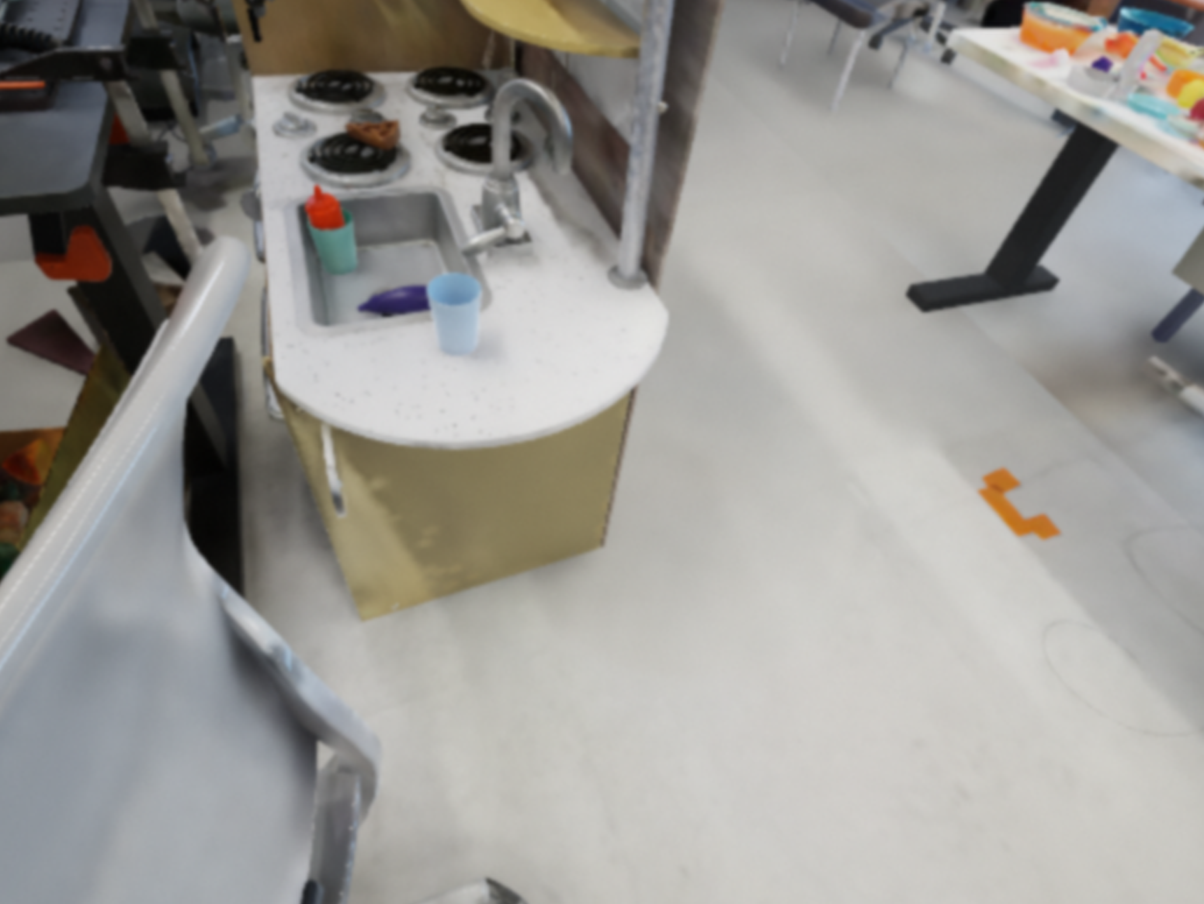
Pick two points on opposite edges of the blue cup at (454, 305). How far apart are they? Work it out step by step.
Actual size ~ 7.7 cm
Endpoints: (454, 273), (454, 356)
Size in the image = 356 - 273 = 83 px
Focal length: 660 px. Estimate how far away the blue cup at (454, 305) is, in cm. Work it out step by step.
Depth = focal length * actual size / size in the image = 660 * 7.7 / 83 = 61.2 cm
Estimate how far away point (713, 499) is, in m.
1.222
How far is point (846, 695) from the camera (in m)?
0.997
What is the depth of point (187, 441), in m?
1.017
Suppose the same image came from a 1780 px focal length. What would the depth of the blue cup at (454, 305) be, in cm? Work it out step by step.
Depth = focal length * actual size / size in the image = 1780 * 7.7 / 83 = 165.1 cm
